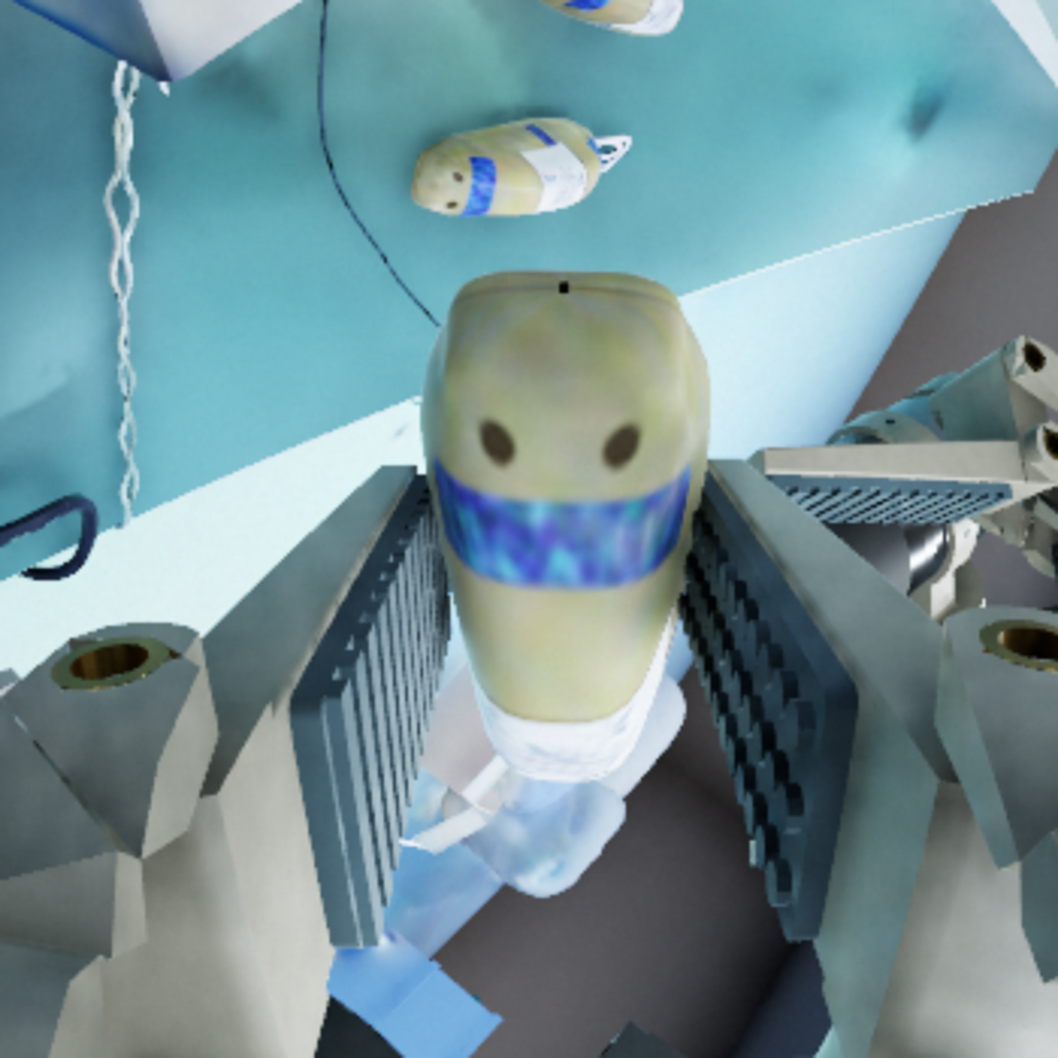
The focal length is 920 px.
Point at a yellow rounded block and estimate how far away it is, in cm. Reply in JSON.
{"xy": [524, 382], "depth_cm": 7.6}
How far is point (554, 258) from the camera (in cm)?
40.7
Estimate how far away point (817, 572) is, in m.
0.064
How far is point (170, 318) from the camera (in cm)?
24.6
